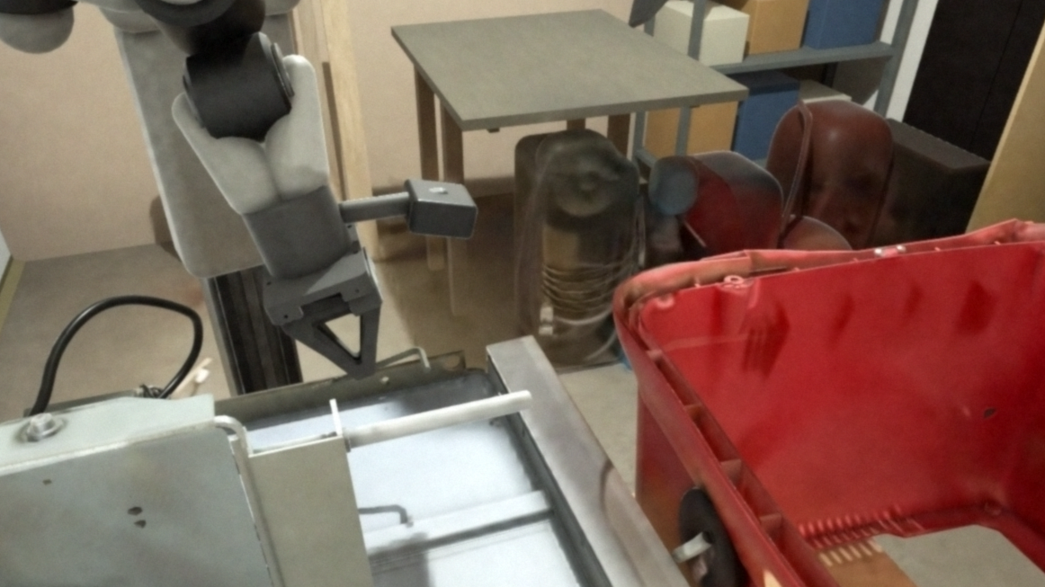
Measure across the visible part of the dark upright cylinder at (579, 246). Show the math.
True size ~ 67.2 cm
Opposite edges: (579, 128), (579, 366)
Size in the image = 366 - 128 = 238 px
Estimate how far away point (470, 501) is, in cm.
57.2
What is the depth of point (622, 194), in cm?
201.5
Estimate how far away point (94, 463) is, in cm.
29.8
